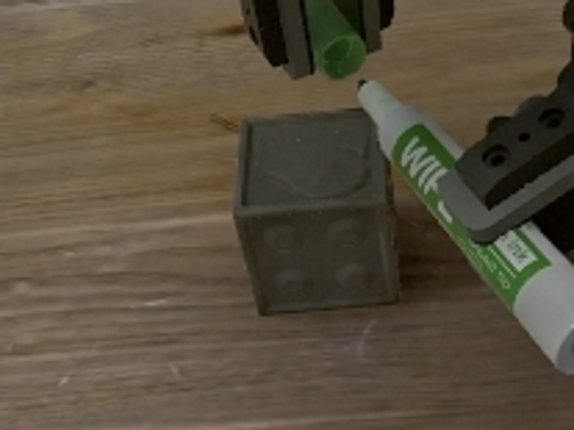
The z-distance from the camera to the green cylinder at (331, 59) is 35.8 cm.
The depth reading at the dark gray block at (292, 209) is 40.6 cm.
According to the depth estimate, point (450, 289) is 43.8 cm from the camera.
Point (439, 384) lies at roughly 40.6 cm from the camera.
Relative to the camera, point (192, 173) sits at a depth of 51.2 cm.
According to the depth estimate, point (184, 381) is 42.6 cm from the camera.
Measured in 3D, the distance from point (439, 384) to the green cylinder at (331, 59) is 12.3 cm.
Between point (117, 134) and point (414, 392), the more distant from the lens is point (117, 134).
